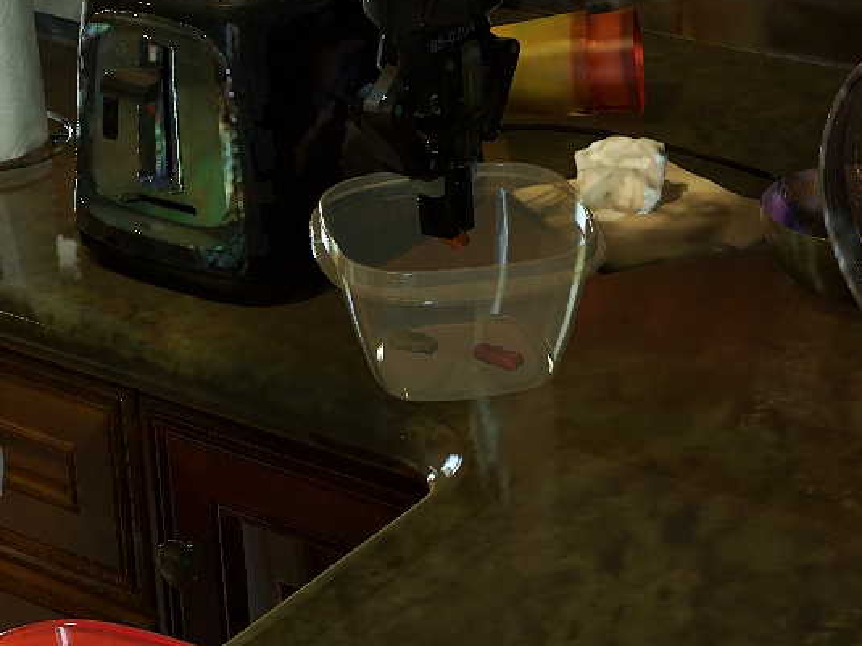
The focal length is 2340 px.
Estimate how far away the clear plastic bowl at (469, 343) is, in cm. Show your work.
Physical size ≈ 13.8 cm
Edge pixels: (343, 294), (599, 269)
Size in the image = √((599 - 343)² + (294 - 269)²) = 257 px
Distance = focal length · physical size / size in the image = 2340 · 13.8 / 257 = 125.6 cm
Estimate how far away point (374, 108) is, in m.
1.20
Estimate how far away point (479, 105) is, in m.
1.25
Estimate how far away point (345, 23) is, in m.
1.39
